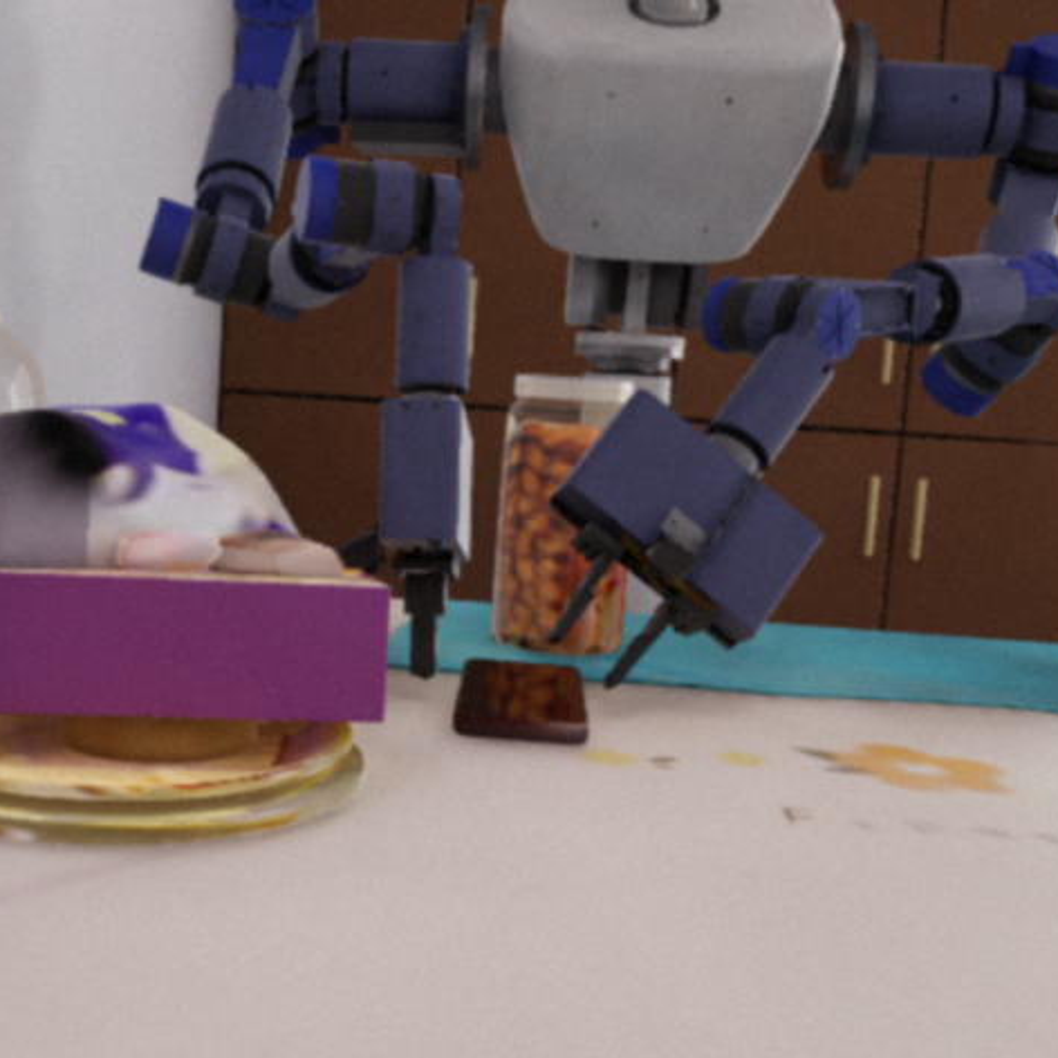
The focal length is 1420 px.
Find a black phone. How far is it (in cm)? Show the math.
Location: (534, 718)
Endpoints: (457, 696), (586, 706)
Size in the image = sqrt((586 - 457)**2 + (706 - 696)**2) = 129 px
Real size ~ 7.7 cm
Distance from the camera = focal length * real size / size in the image = 1420 * 7.7 / 129 = 84.8 cm
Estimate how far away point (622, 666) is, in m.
0.860
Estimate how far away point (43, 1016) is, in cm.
43.4
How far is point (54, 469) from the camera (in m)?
0.664
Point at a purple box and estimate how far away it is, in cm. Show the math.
Location: (290, 657)
Endpoints: (145, 716), (148, 571)
Size in the image = sqrt((148 - 145)**2 + (716 - 571)**2) = 145 px
Real size ~ 6.8 cm
Distance from the camera = focal length * real size / size in the image = 1420 * 6.8 / 145 = 66.6 cm
